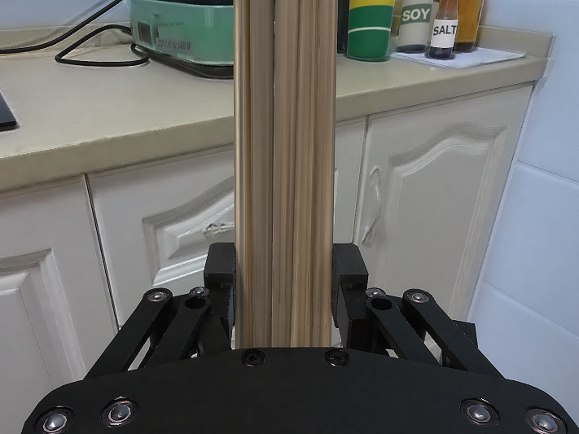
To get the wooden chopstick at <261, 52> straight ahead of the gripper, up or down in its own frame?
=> Up.
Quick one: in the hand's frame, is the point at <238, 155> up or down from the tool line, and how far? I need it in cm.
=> Up by 3.4cm.
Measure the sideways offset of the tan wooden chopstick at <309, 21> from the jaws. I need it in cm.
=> Right by 0.6cm.
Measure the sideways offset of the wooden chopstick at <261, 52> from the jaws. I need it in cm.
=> Left by 0.6cm.
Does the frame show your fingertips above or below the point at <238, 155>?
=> Below.
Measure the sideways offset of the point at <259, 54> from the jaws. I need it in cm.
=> Left by 0.7cm.
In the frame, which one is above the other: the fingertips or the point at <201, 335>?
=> The fingertips.
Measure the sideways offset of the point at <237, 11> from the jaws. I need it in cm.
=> Left by 1.3cm.
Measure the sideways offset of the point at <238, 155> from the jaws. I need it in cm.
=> Left by 1.3cm.
